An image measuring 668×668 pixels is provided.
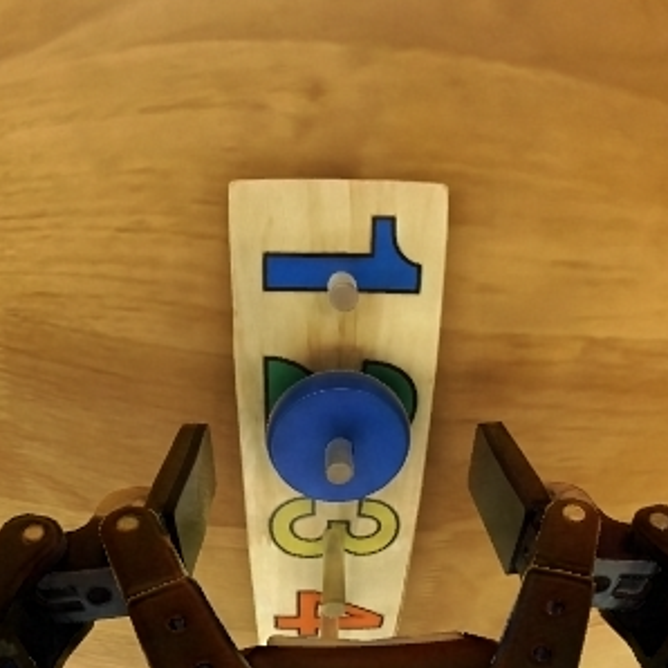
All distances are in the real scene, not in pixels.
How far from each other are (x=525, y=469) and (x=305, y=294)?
0.222 feet

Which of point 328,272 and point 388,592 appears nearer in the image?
point 328,272

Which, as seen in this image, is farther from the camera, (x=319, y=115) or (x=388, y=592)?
(x=388, y=592)

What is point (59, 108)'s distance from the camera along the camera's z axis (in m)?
0.12

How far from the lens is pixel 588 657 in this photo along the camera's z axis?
0.695 ft

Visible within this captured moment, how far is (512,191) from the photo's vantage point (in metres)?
0.13

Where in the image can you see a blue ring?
(288, 444)

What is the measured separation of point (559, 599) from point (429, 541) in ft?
0.37

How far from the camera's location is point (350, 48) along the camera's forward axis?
4.51 inches

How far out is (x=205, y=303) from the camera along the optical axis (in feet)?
0.45

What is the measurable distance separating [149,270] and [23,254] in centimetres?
4.2

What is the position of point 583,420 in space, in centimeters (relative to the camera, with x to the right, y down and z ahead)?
(8.5, 2.9, 15.5)

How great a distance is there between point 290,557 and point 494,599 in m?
0.10

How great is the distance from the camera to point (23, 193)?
0.402 ft

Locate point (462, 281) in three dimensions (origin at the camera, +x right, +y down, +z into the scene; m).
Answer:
(0.036, -0.015, 0.137)

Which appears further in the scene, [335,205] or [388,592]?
[388,592]

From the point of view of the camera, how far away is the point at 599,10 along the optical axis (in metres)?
0.11

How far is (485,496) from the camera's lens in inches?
4.69
